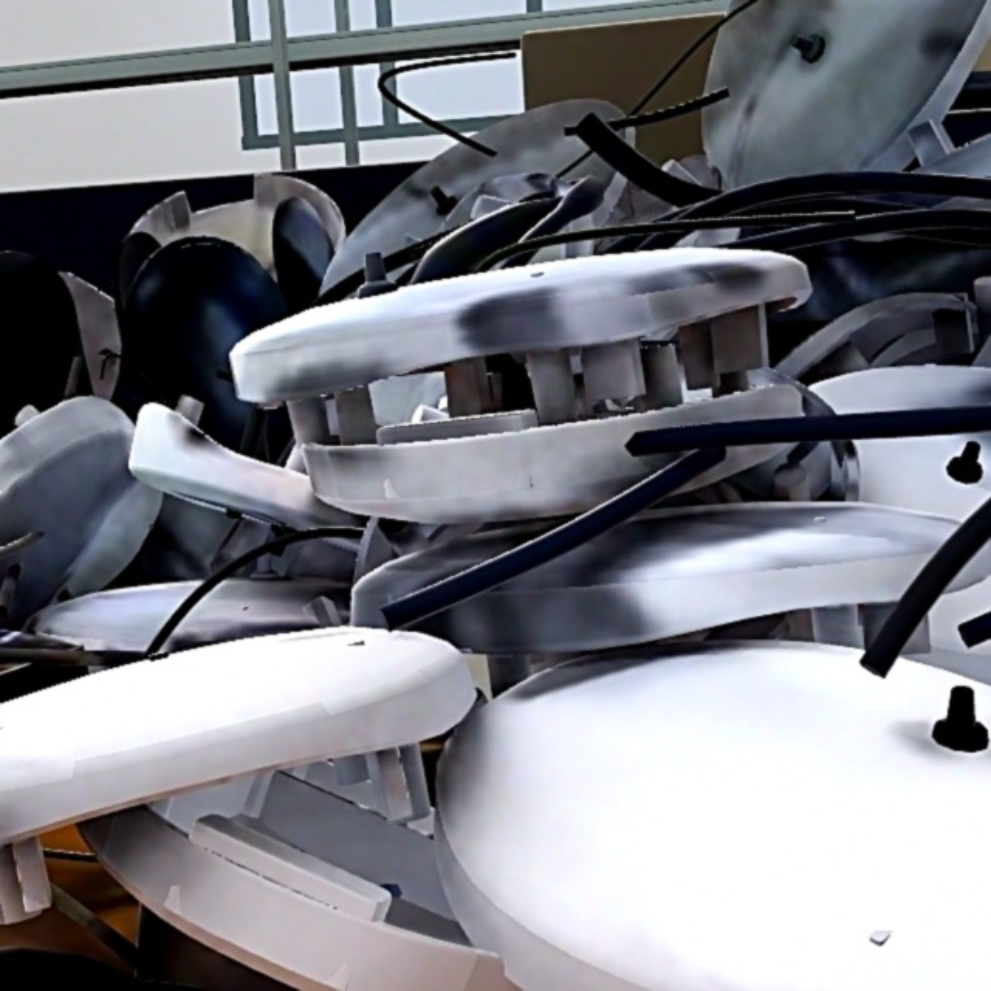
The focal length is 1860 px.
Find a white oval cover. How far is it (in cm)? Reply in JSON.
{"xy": [556, 319], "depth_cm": 35.8}
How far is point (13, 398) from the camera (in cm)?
71.6
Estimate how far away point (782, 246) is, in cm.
47.4
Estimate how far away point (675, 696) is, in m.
0.318
